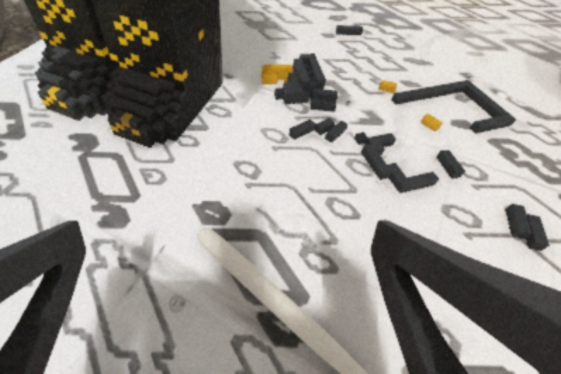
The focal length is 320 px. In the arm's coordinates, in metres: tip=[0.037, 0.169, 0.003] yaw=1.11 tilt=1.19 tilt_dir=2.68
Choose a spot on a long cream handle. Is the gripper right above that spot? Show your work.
Long cream handle: at (281, 301)
Spot straight below the gripper: (231, 312)
Offset right in the image ≈ 0.028 m
Offset up in the image ≈ 0.003 m
Image right, in the arm's axes = (cos(yaw), sin(yaw)) = (cos(1.11), sin(1.11)) = (0.445, 0.896)
Image up, in the arm's axes = (-sin(yaw), cos(yaw)) = (-0.896, 0.445)
Move = offset right × image right + offset up × image up = 0.028 × (0.445, 0.896) + 0.003 × (-0.896, 0.445) = (0.010, 0.026) m
New position = tip + move = (0.037, 0.169) + (0.010, 0.026) = (0.047, 0.195) m
Length of the move = √(0.010² + 0.026²) = 0.028 m
Lined up (within 0.02 m)? 0.028 ≥ 0.02, so no
